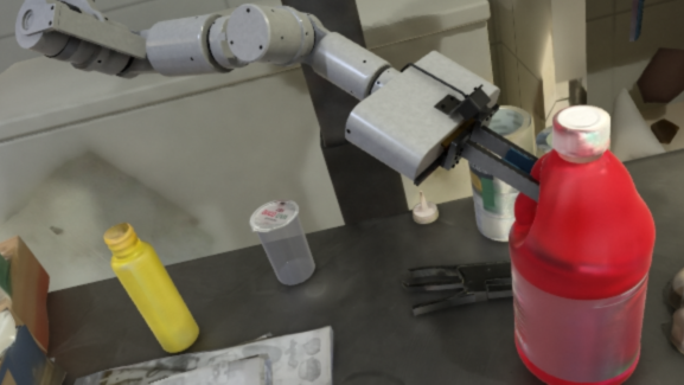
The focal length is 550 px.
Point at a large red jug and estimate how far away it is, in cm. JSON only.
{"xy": [596, 289], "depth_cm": 49.3}
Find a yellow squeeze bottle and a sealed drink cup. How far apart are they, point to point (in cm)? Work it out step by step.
Yellow squeeze bottle: at (154, 308), depth ≈ 73.2 cm
Sealed drink cup: at (285, 239), depth ≈ 80.0 cm
Difference in the image plane ≈ 18.2 cm
Depth difference = 80.0 - 73.2 = 6.8 cm
Straight-line distance = √(difference in the image plane² + depth difference²) = √(18.2² + 6.8²) = 19.4 cm
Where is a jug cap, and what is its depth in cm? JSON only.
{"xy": [579, 124], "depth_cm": 46.4}
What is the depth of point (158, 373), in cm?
74.2
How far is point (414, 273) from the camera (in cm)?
79.5
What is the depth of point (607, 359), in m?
0.550
